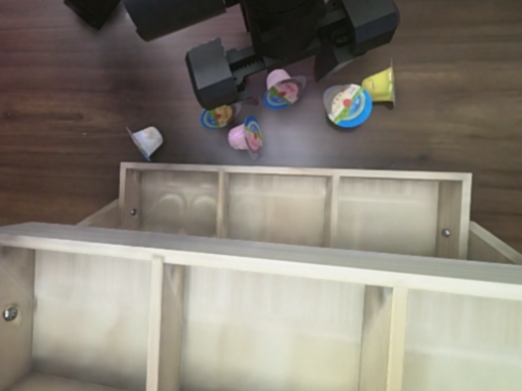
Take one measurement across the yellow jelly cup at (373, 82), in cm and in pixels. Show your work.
True span ≈ 3.5 cm
Opposite edges: (361, 84), (393, 81)
Span in the image = √((393 − 361)² + (84 − 81)²) = 32 px
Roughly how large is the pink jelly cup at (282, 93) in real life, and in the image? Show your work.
True span ≈ 4.4 cm
Opposite edges: (278, 108), (288, 75)
Span in the image = √((288 − 278)² + (108 − 75)²) = 34 px
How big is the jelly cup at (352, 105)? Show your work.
True span ≈ 5.2 cm
Opposite edges: (324, 105), (371, 105)
Span in the image = 371 − 324 = 47 px
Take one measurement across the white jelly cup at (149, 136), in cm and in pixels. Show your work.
True span ≈ 3.4 cm
Opposite edges: (136, 145), (157, 131)
Span in the image = √((157 − 136)² + (145 − 131)²) = 25 px
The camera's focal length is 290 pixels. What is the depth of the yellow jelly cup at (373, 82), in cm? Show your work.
Distance from the camera = focal length × true span / span in the image = 290 × 3.5 / 32 = 31.7 cm
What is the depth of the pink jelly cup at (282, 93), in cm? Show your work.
Distance from the camera = focal length × true span / span in the image = 290 × 4.4 / 34 = 37.5 cm
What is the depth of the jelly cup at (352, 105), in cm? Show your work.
Distance from the camera = focal length × true span / span in the image = 290 × 5.2 / 47 = 32.1 cm
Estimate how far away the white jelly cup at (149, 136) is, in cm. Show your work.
Distance from the camera = focal length × true span / span in the image = 290 × 3.4 / 25 = 39.4 cm
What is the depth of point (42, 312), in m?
0.239
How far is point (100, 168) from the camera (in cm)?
43.6
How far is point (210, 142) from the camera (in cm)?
40.3
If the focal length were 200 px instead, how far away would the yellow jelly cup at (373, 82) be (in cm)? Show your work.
Distance from the camera = focal length × true span / span in the image = 200 × 3.5 / 32 = 21.9 cm
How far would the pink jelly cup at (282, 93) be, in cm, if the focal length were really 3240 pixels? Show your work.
Distance from the camera = focal length × true span / span in the image = 3240 × 4.4 / 34 = 419.3 cm
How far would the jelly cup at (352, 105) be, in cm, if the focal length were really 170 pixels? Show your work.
Distance from the camera = focal length × true span / span in the image = 170 × 5.2 / 47 = 18.8 cm
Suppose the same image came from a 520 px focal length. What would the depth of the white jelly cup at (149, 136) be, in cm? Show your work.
Distance from the camera = focal length × true span / span in the image = 520 × 3.4 / 25 = 70.7 cm
